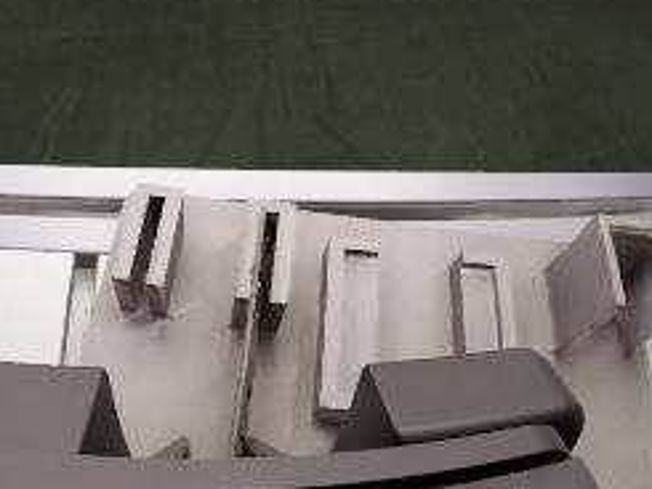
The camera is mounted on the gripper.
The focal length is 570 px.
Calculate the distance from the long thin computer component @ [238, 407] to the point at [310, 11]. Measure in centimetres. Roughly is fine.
They're about 160 centimetres apart.
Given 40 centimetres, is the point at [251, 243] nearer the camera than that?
Yes
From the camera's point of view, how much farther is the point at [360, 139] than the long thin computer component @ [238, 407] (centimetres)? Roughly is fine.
Estimated 121 centimetres.
